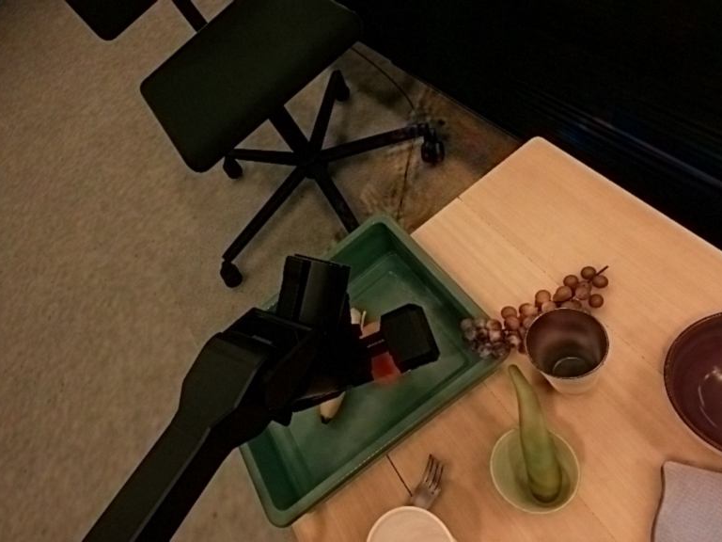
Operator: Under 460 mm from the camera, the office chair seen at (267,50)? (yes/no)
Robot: No
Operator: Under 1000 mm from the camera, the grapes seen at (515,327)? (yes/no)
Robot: Yes
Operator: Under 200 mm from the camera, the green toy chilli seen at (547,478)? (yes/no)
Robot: No
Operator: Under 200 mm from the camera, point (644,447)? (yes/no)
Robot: No
